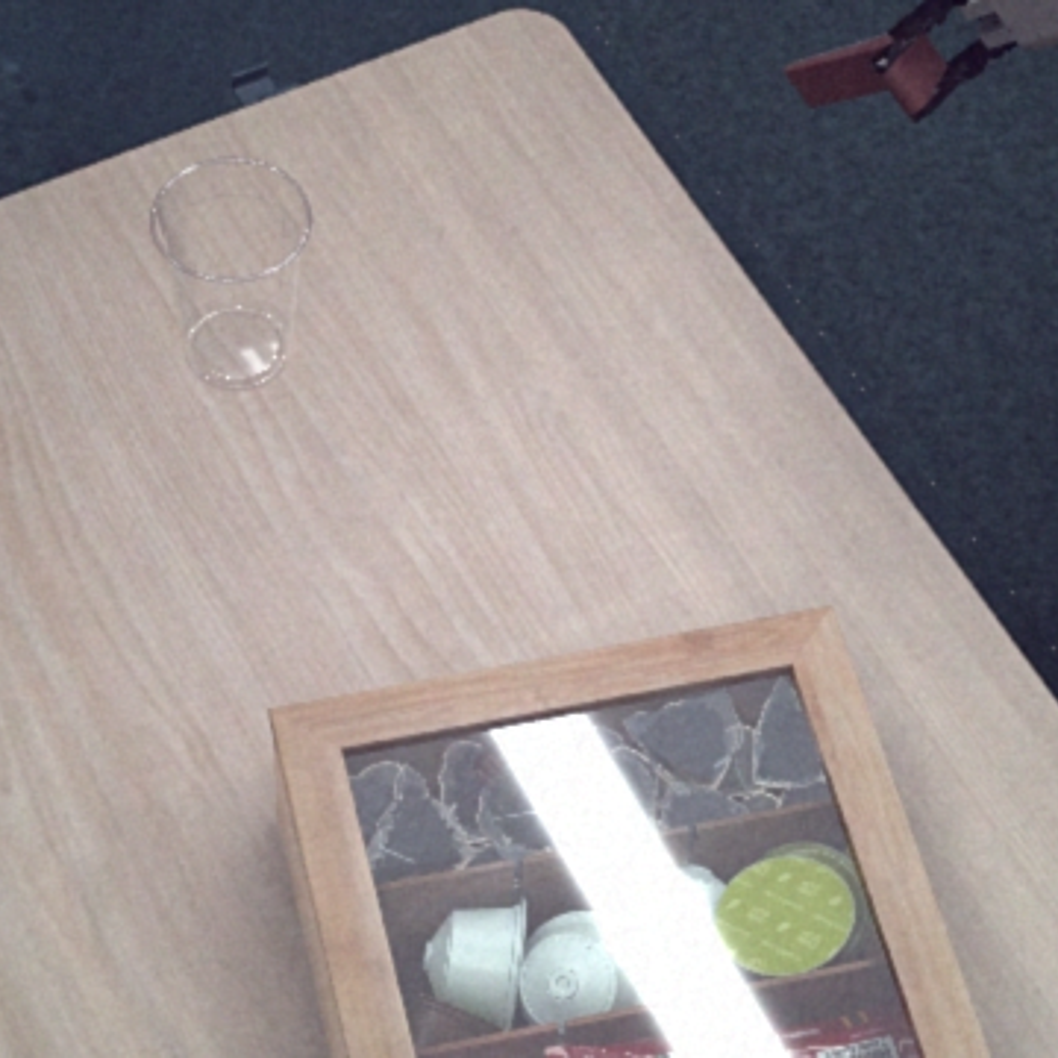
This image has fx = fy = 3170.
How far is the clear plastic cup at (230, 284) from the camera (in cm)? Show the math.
True span: about 10.8 cm
Endpoints: (230, 156), (230, 390)
Span in the image = 390 - 156 = 234 px
Depth = focal length * true span / span in the image = 3170 * 10.8 / 234 = 146.3 cm
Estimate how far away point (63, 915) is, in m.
1.28
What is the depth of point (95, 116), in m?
2.40
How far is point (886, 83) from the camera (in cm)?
126.0
